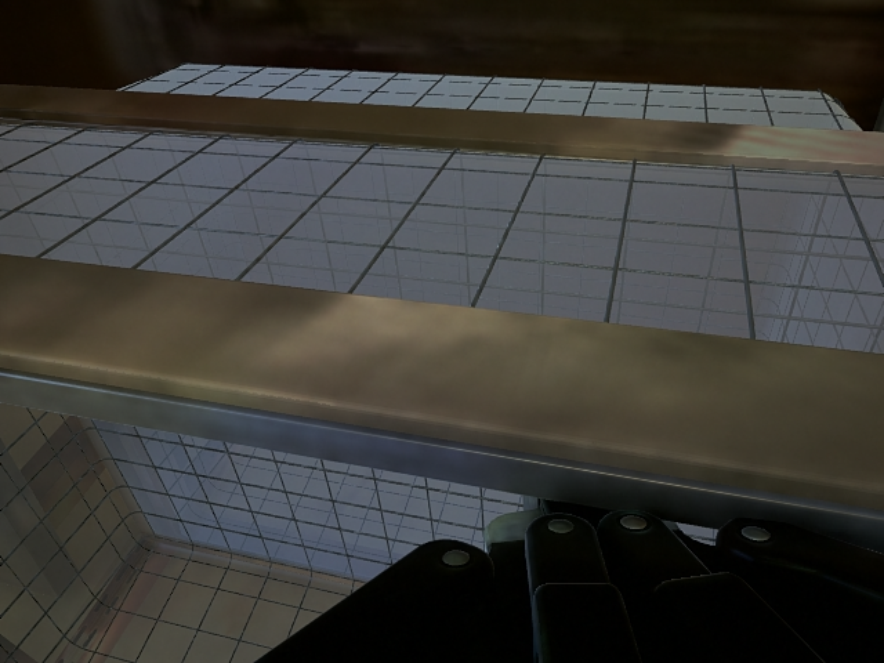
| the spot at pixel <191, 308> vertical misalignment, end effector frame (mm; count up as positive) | +40 |
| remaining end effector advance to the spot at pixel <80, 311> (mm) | 12 |
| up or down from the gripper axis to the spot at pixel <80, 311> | up |
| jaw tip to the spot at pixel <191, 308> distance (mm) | 90 |
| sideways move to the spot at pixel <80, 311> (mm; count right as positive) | -105 |
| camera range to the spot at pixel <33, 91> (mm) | 434 |
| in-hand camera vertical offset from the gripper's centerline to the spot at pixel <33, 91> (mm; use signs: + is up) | +107 |
